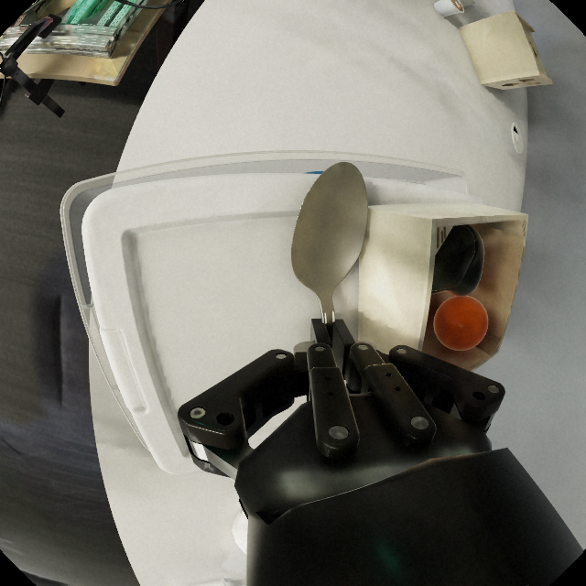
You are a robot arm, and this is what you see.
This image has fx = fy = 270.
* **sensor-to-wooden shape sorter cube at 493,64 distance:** 27.7 cm
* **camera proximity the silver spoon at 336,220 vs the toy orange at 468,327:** the silver spoon
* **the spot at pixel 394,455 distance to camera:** 6.4 cm
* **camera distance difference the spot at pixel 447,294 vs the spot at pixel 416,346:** 8.6 cm
